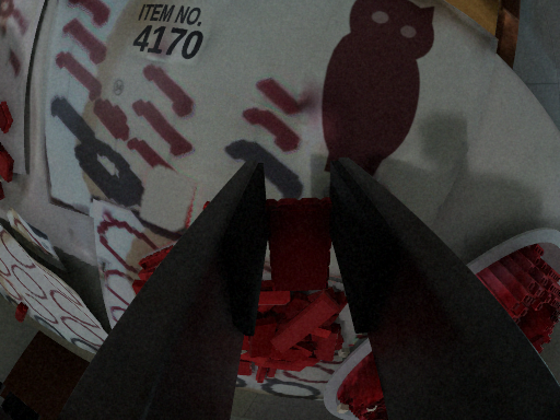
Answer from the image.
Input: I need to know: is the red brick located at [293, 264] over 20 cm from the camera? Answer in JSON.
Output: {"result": false}
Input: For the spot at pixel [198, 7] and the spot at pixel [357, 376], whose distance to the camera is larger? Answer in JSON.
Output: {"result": "spot at pixel [357, 376]"}
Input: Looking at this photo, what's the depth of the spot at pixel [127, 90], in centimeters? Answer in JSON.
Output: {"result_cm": 11.4}
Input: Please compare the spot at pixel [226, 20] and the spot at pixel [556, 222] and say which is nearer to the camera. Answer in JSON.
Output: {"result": "spot at pixel [226, 20]"}
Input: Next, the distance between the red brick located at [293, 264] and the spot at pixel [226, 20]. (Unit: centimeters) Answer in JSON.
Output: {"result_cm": 12.4}
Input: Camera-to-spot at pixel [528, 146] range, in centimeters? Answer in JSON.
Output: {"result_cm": 12.4}
